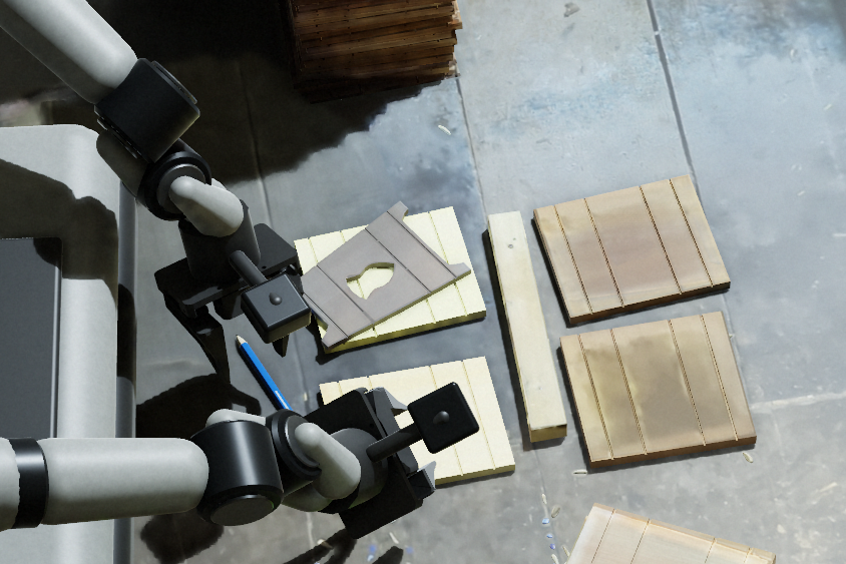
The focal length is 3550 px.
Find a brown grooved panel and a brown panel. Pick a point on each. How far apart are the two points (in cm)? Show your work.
Brown grooved panel: pixel (621, 374), depth: about 288.9 cm
Brown panel: pixel (604, 248), depth: about 296.9 cm
Gap in the image plane: about 10.3 cm
Depth gap = 296.9 - 288.9 = 8.0 cm
Total distance = sqrt(gap in the image plane^2 + depth gap^2) = sqrt(10.3^2 + 8.0^2) = 13.0 cm
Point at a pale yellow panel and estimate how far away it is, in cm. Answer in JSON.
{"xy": [429, 313], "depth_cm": 293.8}
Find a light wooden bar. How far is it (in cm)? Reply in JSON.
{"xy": [530, 359], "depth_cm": 289.5}
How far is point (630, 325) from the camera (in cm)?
293.2
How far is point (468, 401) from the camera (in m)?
2.884
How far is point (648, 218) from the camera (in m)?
2.986
